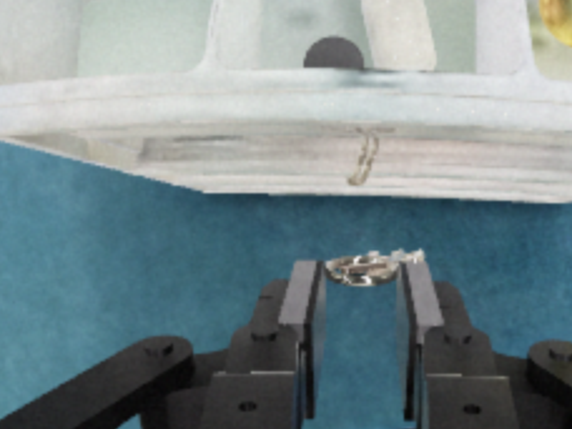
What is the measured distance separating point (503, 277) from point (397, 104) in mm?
261

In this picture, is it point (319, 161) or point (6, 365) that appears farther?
point (6, 365)

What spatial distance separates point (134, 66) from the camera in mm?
195

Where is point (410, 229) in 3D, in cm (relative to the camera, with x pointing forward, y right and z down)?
(36.8, 7.1, 0.8)

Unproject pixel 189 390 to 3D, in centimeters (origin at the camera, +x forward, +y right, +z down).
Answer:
(10.8, -1.7, 3.0)

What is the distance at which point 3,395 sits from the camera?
39.8cm

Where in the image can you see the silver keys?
(365, 262)

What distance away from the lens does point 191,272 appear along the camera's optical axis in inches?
15.05

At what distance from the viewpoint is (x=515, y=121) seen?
126 mm

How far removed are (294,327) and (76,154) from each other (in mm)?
103

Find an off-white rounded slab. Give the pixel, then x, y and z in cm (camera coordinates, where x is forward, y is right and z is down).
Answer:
(382, 8), at (16.4, 2.4, -5.4)

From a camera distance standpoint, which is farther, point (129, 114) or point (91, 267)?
point (91, 267)

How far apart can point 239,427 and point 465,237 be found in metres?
0.305

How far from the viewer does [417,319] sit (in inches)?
4.76

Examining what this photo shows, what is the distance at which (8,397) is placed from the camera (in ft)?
1.303

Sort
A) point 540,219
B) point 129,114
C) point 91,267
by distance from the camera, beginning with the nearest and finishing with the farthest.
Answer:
point 129,114
point 540,219
point 91,267

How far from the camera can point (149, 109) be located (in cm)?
13.5

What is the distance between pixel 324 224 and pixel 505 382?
0.287m

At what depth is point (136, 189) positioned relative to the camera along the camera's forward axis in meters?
0.386
